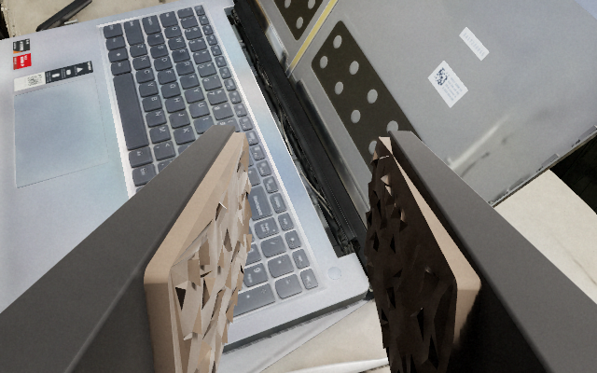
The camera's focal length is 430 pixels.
* **the surface at [401, 109] range from camera:** 0.277 m.
* **the surface at [50, 92] vs the long black strip at [354, 225] nearer:** The long black strip at [354, 225].
* **shallower of the surface at [546, 1] and the surface at [448, 67]:** The surface at [546, 1].
* **the surface at [236, 29] depth value:** 0.445 m.
* **the surface at [483, 191] z-depth:** 0.231 m.
